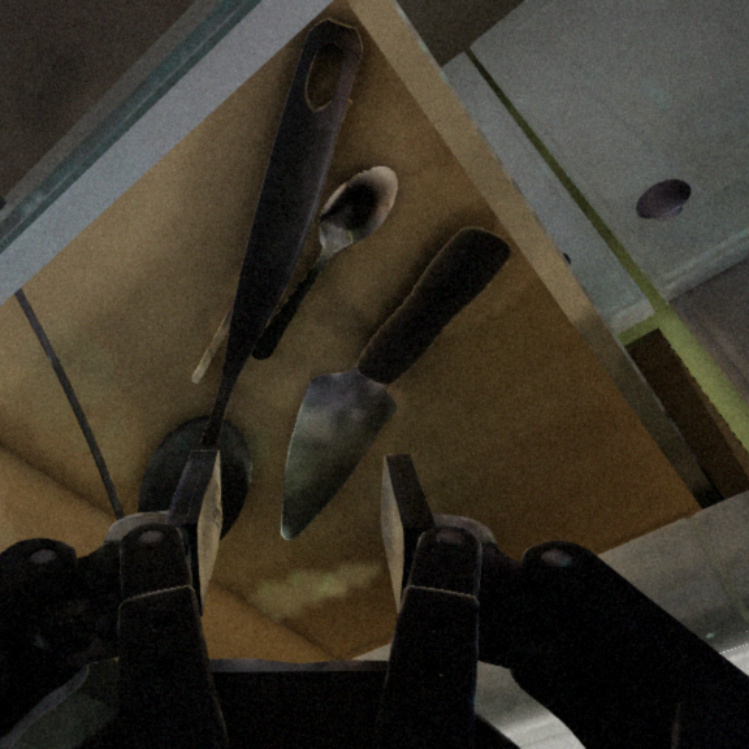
Before grasping, in my camera's picture, do I need to go up or down to point straight at pixel (151, 76)? -> Judging by the wrist camera, the tool tip reaches alignment with pixel (151, 76) by moving up.
Before grasping, in my camera's picture, do I need to go up or down to point straight at the black serving spoon at (289, 156)? -> Judging by the wrist camera, the tool tip reaches alignment with the black serving spoon at (289, 156) by moving up.
Before grasping, in my camera's picture, do I need to go up or down to point straight at the spoon at (337, 216)? -> Judging by the wrist camera, the tool tip reaches alignment with the spoon at (337, 216) by moving up.
Before grasping, in my camera's picture, do I need to go up or down to point straight at pixel (620, 565)? -> Judging by the wrist camera, the tool tip reaches alignment with pixel (620, 565) by moving down.
What's the lateral misalignment of the spoon at (337, 216) relative to the jaws? -> The horizontal offset in the image from the tool tip to the spoon at (337, 216) is 1.6 cm to the right.
Forward gap along the gripper's axis between gripper tips and the cake server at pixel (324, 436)? -> Only counting the approach direction, the cake server is forward of the fingertip plane by 22.5 cm.
Check whether pixel (688, 475) sits less than 36 cm away from the jaw tips. Reply YES or NO. -> YES
